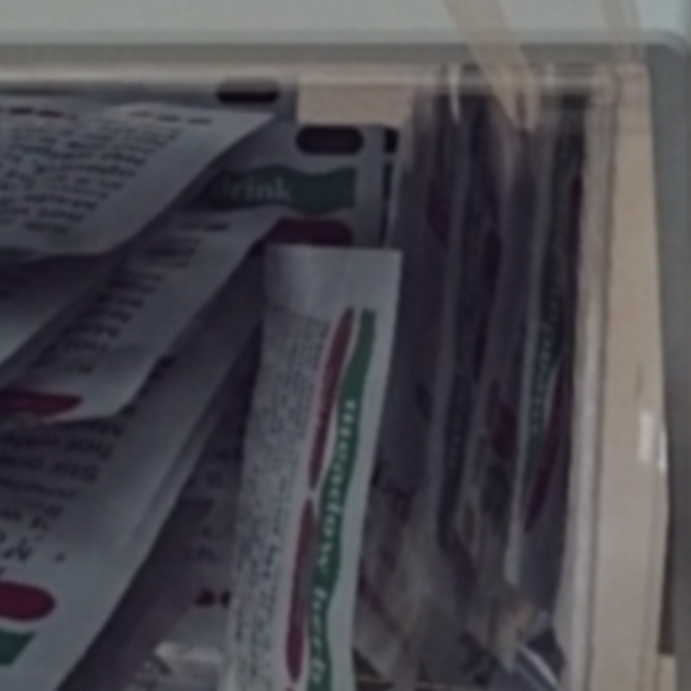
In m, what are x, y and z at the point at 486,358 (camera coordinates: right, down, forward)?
(0.014, 0.001, 0.139)

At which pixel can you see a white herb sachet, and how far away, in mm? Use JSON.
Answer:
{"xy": [10, 623], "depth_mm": 146}

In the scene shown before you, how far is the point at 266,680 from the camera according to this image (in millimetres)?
154

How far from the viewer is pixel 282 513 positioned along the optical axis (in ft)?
0.504

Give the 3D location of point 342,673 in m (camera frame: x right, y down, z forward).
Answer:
(0.000, 0.031, 0.131)

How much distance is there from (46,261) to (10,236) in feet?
0.096

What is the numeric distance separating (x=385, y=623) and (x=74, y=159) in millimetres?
70

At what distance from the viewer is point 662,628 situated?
201 millimetres

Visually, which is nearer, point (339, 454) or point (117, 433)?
point (339, 454)

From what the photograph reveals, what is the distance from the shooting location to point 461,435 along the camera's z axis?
15.0 centimetres

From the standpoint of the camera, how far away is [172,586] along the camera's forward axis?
7.99 inches

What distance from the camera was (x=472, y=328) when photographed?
156mm

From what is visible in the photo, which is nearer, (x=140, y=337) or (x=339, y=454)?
(x=339, y=454)

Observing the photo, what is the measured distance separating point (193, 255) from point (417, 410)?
0.135 ft

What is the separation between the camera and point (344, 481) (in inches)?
5.32

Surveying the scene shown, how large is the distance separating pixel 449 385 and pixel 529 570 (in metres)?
0.021

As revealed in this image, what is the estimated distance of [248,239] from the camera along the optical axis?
18.4 centimetres

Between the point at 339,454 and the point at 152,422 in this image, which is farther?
the point at 152,422
